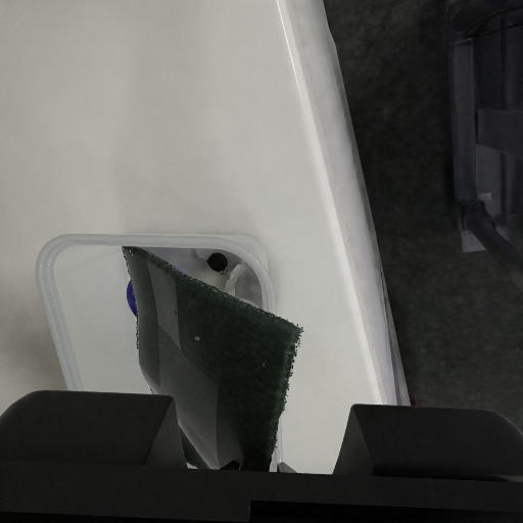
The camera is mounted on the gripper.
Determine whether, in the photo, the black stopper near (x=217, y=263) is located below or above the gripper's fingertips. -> In the photo, the black stopper near (x=217, y=263) is above the gripper's fingertips.
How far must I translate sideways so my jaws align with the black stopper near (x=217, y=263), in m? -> Approximately 0.024 metres to the left.
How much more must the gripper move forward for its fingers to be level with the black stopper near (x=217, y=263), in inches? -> Approximately 3.3 inches.
